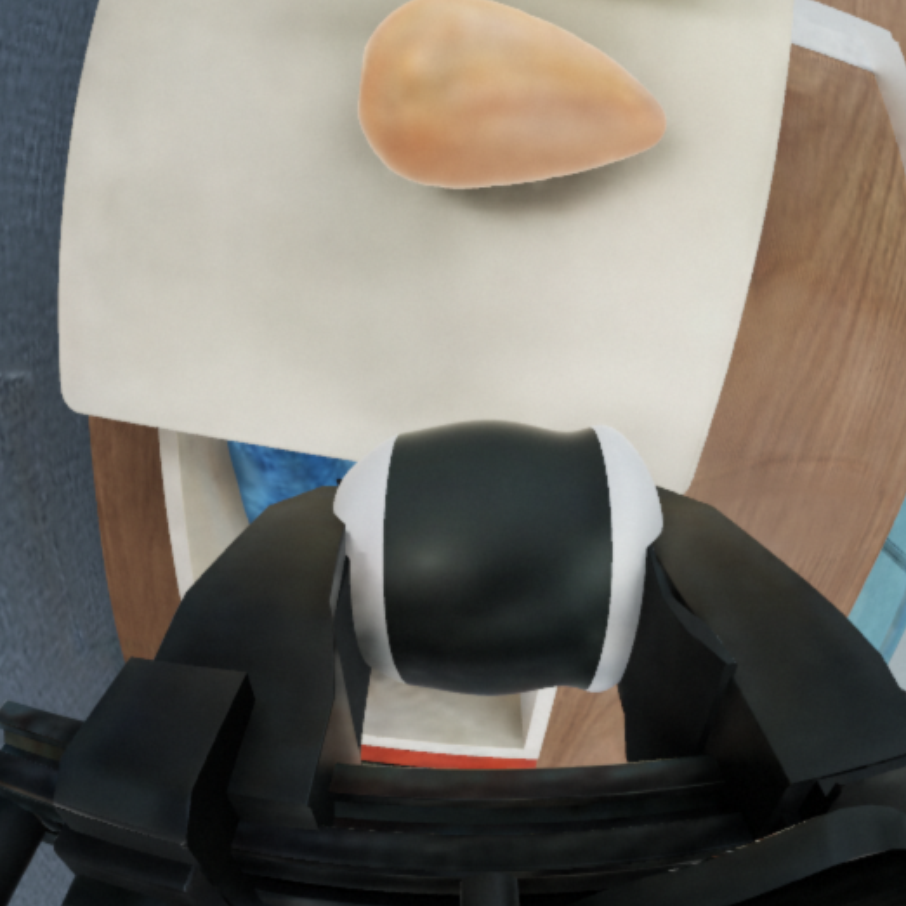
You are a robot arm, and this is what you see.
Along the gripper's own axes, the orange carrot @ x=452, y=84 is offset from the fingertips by 0.01 m to the left, 0.06 m up and 0.01 m forward.
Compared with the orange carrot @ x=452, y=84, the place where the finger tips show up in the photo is lower.
